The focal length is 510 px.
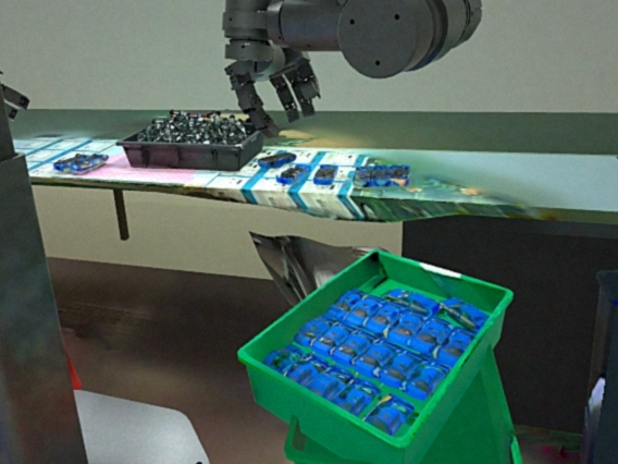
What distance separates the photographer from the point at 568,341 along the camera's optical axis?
1.503m

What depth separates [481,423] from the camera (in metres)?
1.090

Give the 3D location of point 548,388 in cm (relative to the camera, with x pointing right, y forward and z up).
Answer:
(67.2, 157.9, -42.8)

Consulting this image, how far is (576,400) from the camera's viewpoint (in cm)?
157.8

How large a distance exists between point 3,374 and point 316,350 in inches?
24.31

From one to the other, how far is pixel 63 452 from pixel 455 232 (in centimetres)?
104.6

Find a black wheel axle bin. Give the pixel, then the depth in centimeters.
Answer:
[167, 154], 160.4 centimeters

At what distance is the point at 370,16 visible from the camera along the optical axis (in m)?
0.397

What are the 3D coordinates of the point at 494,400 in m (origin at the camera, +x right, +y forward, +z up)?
(0.356, 1.081, -0.318)

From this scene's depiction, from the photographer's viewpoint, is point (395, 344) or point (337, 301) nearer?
point (395, 344)

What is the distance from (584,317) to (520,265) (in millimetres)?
218

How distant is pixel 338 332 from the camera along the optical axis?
45.72 inches

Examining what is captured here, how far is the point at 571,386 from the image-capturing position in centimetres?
156.1

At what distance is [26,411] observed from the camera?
75.5cm

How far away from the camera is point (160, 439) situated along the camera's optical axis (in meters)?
1.063

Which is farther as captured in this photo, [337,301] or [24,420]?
[337,301]

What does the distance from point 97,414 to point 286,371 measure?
42.9cm

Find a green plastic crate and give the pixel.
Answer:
[354,438]

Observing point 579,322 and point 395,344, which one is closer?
point 395,344
